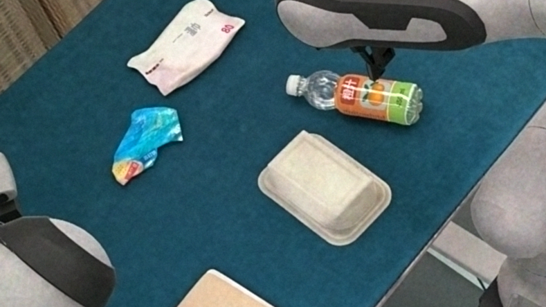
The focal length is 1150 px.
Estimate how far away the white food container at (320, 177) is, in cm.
168.5
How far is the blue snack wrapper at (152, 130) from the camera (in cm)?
174.6
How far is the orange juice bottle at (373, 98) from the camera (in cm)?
174.7
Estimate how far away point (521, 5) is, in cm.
101.6
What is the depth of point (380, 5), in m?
1.078
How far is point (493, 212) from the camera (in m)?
1.245
